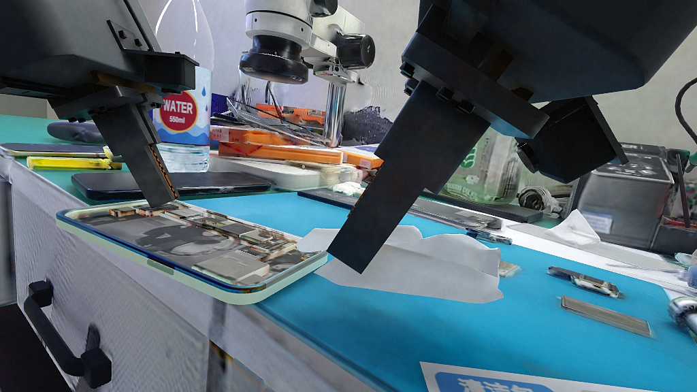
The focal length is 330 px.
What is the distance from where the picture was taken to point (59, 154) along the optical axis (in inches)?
15.30

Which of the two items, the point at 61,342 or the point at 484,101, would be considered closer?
the point at 484,101

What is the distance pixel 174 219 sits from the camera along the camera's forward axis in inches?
8.51

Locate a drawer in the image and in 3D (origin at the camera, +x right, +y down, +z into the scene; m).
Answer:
[89, 335], at (-0.202, 0.108, 0.255)

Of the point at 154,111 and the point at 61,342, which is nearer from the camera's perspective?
the point at 61,342

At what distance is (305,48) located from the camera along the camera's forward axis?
18.85 inches

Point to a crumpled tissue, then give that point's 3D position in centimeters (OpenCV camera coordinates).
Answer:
[578,227], at (23.6, 3.2, 33.4)

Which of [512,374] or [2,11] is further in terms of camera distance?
[2,11]

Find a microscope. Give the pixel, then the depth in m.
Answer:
(276, 30), 0.414 m

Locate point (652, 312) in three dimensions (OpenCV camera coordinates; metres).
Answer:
(0.169, 0.065, 0.182)

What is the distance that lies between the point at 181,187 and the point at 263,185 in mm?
84

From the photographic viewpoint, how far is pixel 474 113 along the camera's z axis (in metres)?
0.10

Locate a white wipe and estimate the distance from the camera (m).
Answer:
(444,265), 0.134 m

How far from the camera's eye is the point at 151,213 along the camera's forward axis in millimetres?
218

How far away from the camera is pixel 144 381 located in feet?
0.66

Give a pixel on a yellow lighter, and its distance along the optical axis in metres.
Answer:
(61,165), 0.336 metres

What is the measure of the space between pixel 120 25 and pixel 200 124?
0.608ft

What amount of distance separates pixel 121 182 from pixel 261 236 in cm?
16.4

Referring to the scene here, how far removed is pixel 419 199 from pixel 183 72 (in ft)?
0.98

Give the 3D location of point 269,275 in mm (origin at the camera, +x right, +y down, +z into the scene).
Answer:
(-38, 38, 156)

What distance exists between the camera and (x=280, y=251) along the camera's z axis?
0.597ft

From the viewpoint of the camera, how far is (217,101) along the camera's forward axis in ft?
2.85
